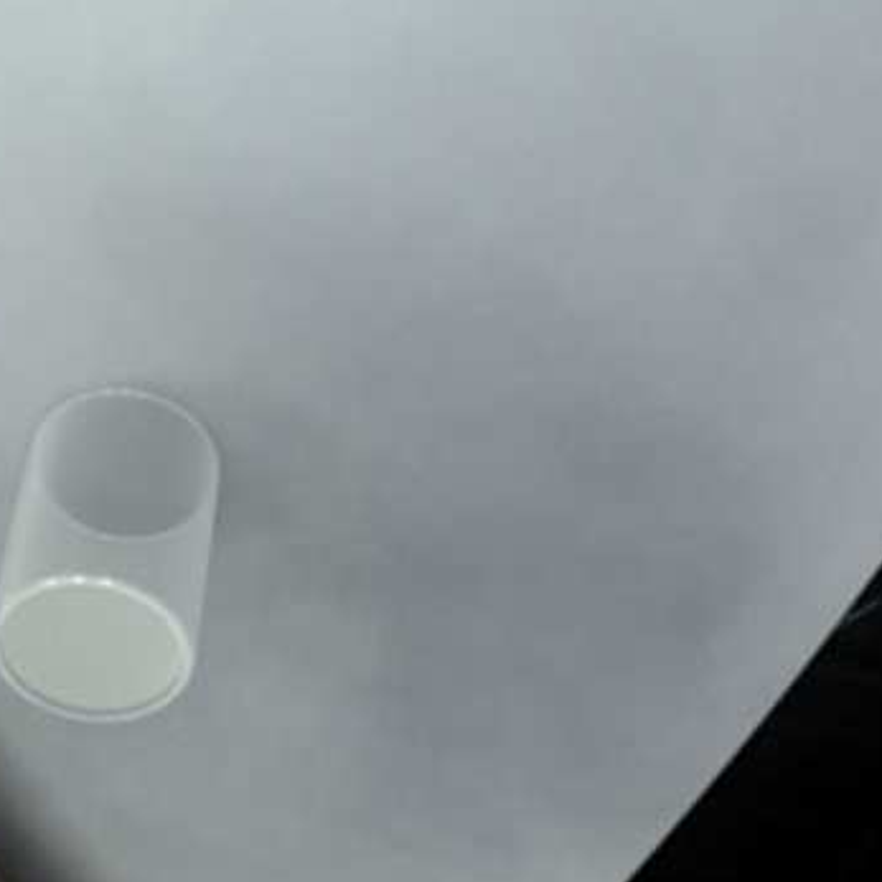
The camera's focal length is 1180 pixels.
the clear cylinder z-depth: 4.9 in.
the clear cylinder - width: 0.8 in.
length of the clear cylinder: 1.5 in.
